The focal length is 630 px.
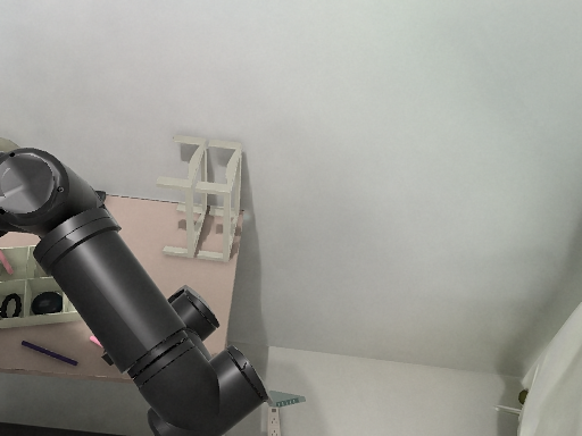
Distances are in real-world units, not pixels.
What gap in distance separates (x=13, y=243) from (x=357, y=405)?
3.537 ft

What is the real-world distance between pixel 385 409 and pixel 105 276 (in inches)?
55.73

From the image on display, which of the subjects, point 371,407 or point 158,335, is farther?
point 371,407

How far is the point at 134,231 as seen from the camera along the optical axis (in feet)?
4.945

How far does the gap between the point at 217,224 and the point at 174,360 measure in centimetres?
89.3

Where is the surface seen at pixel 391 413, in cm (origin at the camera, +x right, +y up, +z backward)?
(30.2, -58.8, -188.0)

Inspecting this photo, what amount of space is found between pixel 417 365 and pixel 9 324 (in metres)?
1.252

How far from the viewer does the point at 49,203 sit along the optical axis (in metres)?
0.660

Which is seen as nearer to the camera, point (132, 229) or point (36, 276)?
point (36, 276)

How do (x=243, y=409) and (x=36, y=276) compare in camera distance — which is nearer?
(x=243, y=409)

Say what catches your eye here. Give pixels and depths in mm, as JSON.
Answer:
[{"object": "black hair tie", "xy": [2, 313], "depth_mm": 1288}, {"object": "power strip", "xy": [272, 418], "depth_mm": 1807}]

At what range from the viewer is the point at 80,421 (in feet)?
5.841

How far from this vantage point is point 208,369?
0.683 meters

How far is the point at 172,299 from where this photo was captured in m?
1.011

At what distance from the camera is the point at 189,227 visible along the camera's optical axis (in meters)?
1.391

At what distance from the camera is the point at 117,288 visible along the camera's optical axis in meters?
0.662

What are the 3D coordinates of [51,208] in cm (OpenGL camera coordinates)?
(-25.2, 1.0, -66.1)

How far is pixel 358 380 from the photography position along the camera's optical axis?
1.952 m
